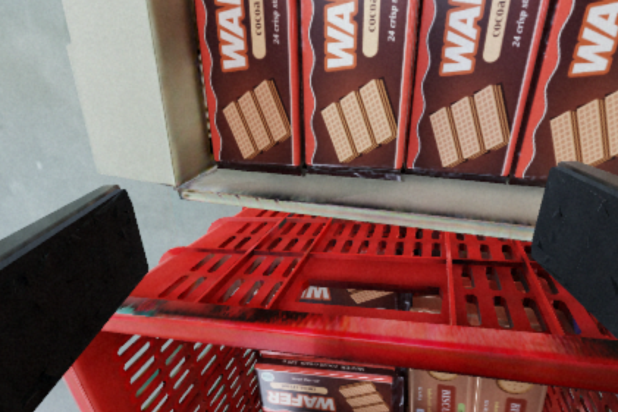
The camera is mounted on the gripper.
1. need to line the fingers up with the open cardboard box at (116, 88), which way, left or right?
Left.
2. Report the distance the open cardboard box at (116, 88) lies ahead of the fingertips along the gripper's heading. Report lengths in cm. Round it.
24 cm.
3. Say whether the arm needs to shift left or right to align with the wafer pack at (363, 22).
Right.
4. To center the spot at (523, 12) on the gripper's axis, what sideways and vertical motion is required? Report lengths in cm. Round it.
Right: 13 cm / up: 6 cm.
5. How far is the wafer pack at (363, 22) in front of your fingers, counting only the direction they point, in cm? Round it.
24 cm.
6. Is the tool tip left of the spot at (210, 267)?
No.
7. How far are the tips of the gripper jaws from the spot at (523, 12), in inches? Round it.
11 in.
